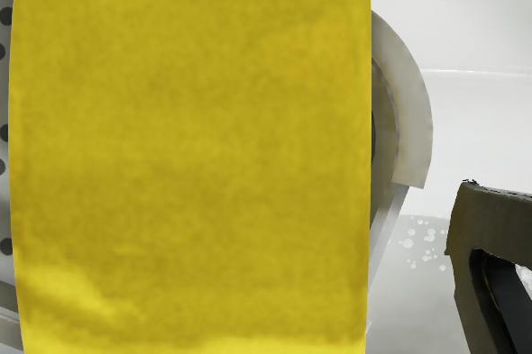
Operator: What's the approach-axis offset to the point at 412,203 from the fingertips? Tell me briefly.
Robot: 18.6 cm more.
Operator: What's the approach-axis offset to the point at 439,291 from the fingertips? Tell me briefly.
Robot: 17.5 cm more.
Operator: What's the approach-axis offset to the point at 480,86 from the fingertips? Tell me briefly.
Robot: 11.0 cm more.
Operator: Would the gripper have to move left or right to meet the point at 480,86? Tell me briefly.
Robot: My answer: right.
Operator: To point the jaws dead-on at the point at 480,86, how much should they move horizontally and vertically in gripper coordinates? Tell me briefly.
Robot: Go 9.6 cm right and 1.1 cm down.
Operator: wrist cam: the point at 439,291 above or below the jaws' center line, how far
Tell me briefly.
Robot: Approximately 16.3 cm down.
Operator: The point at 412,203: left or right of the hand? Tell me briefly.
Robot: Right.
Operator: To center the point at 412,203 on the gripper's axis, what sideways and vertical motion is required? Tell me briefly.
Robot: The gripper should go 10.5 cm right and 10.7 cm down.
